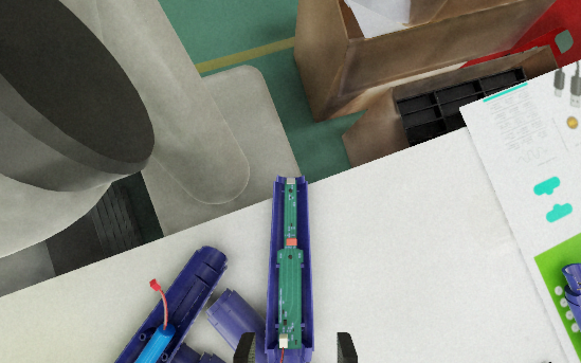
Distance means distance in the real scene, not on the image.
The distance from point 251,275 to point 30,324 is 7 in.
The distance between the lens and the purple shell at 292,276 is 7 in.
The nearer to the camera, of point 199,44 and point 251,275, is point 251,275.
The distance from the camera to point 443,186 comes out to 8 in.
The picture puts point 0,52 at a depth of 3 in.
Depth-wise, point 151,173 exceeds point 30,324 by 19 in.
